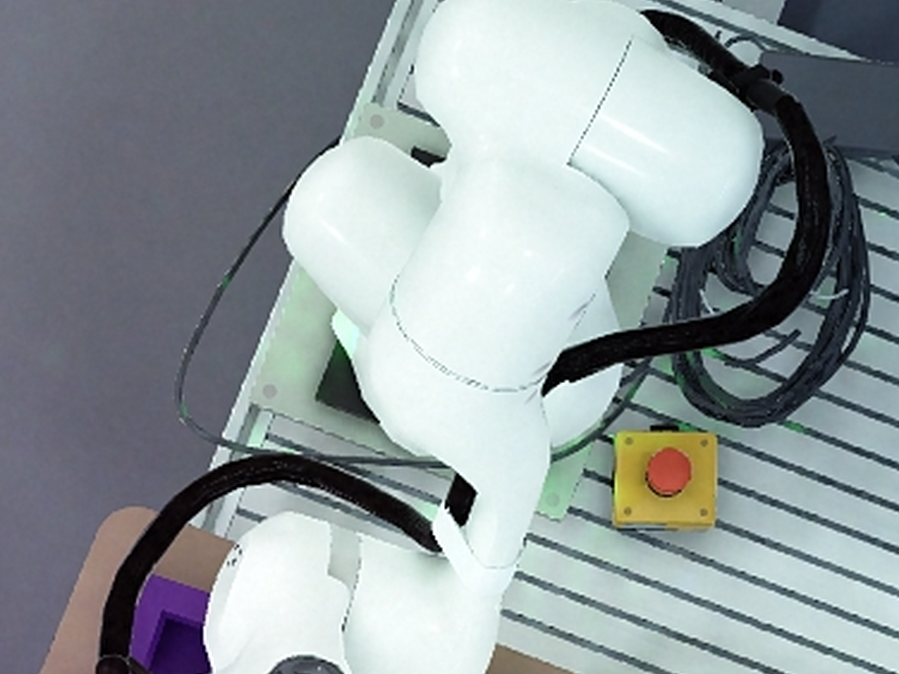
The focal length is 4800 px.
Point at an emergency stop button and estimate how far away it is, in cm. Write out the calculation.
Position in the image: (644, 488)
Edges: (612, 478), (716, 478)
Apparent size = 716 - 612 = 104 px
Actual size ~ 7.7 cm
Depth = focal length * actual size / apparent size = 4800 * 7.7 / 104 = 355.4 cm
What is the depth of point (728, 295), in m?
3.629
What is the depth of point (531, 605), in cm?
358.4
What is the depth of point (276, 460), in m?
3.261
